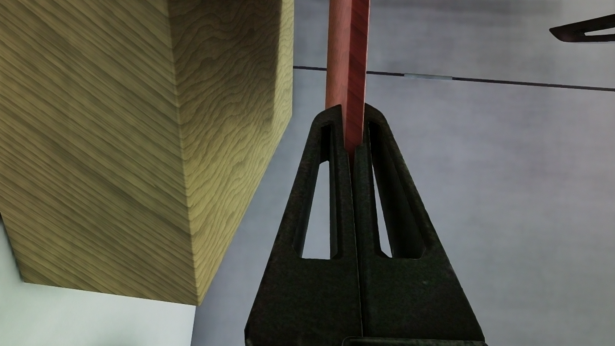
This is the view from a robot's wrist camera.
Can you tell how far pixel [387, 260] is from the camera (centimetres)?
Its depth is about 7.6cm.
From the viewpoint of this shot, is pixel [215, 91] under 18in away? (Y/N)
Y
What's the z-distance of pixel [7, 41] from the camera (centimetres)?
Depth: 14.6cm.
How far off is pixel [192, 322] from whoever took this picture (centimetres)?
The depth is 43.0cm.
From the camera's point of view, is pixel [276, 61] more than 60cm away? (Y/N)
N
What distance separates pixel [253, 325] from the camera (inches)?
That's 2.6in.
